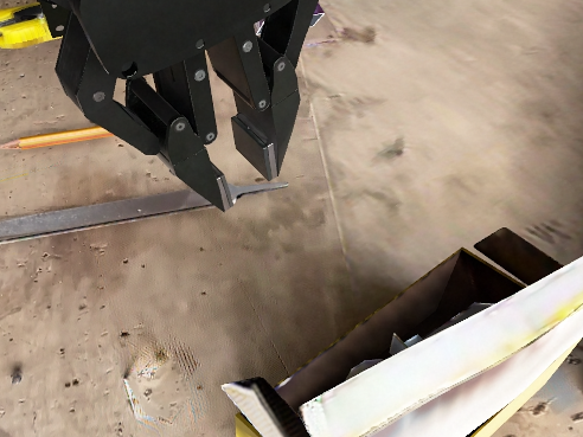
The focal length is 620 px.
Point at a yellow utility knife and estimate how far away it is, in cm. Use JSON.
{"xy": [18, 32], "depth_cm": 44.2}
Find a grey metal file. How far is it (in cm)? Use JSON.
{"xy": [161, 203], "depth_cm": 39.4}
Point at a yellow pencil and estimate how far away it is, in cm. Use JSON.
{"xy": [40, 142], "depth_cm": 42.7}
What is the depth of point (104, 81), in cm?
19.3
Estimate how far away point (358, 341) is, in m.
0.29
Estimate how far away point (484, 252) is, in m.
0.30
